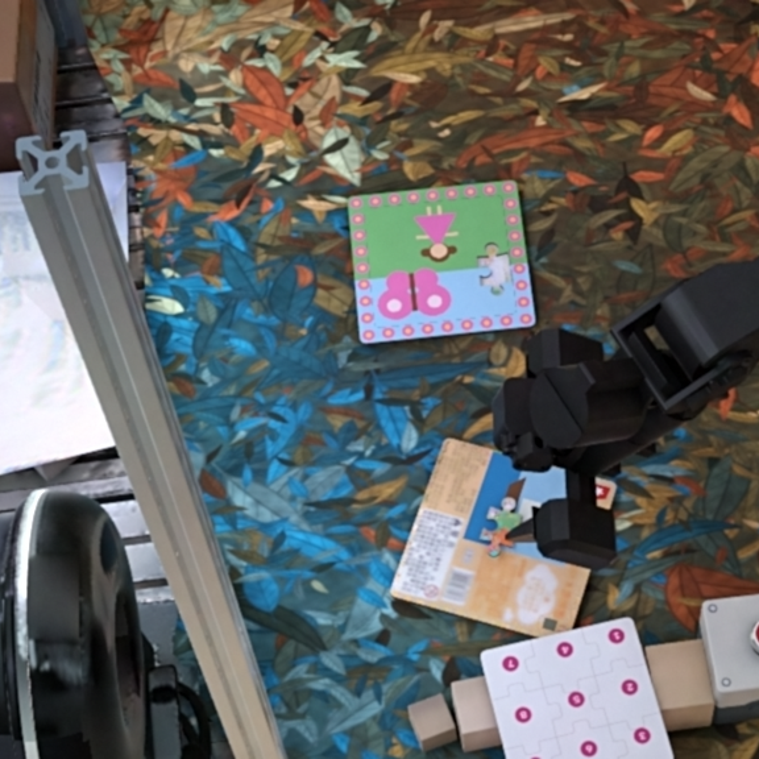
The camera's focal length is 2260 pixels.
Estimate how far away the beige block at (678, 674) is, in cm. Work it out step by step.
True span: about 6.9 cm
Edge pixels: (672, 643), (689, 728)
Apparent span = sqrt((689 - 672)^2 + (728 - 643)^2) = 87 px
Depth = focal length * true span / apparent span = 2260 * 6.9 / 87 = 179.2 cm
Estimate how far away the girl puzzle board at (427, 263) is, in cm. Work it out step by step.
True span: about 14.7 cm
Edge pixels: (354, 271), (525, 254)
Apparent span = sqrt((525 - 354)^2 + (271 - 254)^2) = 172 px
Depth = focal length * true span / apparent span = 2260 * 14.7 / 172 = 193.2 cm
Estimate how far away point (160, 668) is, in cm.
172.8
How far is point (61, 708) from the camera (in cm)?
149.9
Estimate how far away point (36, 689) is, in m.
1.50
